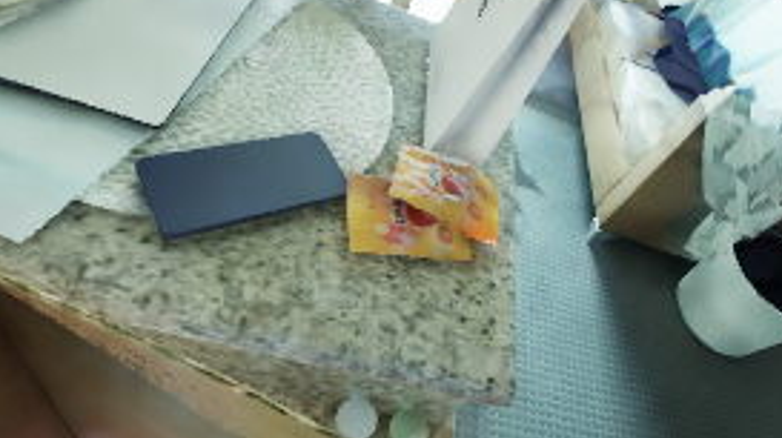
What would a ruler say the dark mobile phone is, lengthwise (inches)? Return JSON. Answer: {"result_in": 5.8}
Tell me the distance from the viewpoint to the round woven placemat. Give it in inches. Return JSON. Answer: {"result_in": 21.7}
Out of the white paper bag at pixel [468, 124] and the round white container, which is closer in? Return JSON. Answer: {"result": "white paper bag"}
